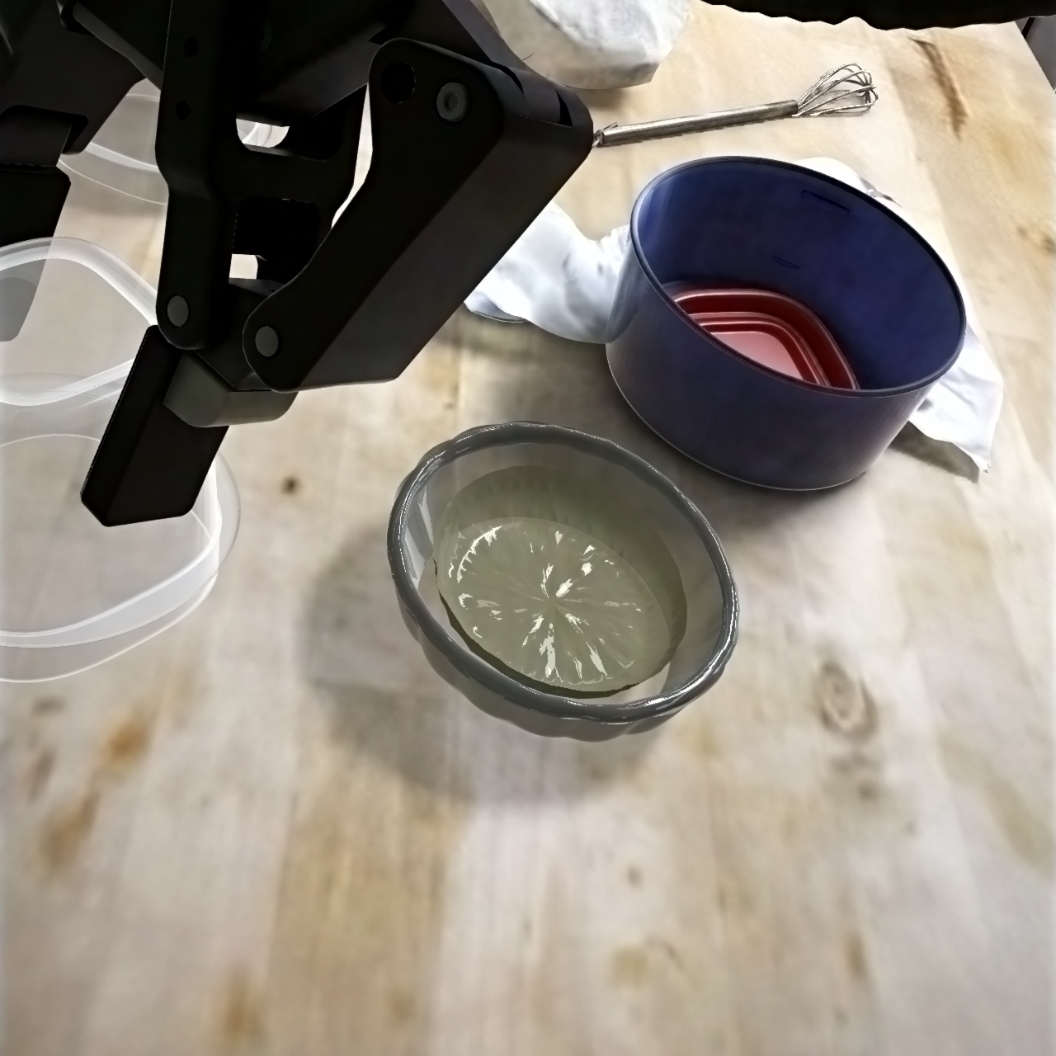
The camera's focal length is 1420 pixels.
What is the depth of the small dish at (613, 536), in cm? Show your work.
Real size ~ 9.4 cm
Opposite edges: (417, 464), (697, 697)
Apparent size = sqrt((697 - 417)**2 + (697 - 464)**2) = 364 px
Distance = focal length * real size / apparent size = 1420 * 9.4 / 364 = 36.7 cm
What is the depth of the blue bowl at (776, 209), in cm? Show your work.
Real size ~ 10.6 cm
Opposite edges: (632, 208), (904, 425)
Apparent size = sqrt((904 - 632)**2 + (425 - 208)**2) = 348 px
Distance = focal length * real size / apparent size = 1420 * 10.6 / 348 = 43.3 cm
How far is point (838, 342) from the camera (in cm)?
48.8
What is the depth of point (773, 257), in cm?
48.8
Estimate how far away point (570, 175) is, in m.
0.211
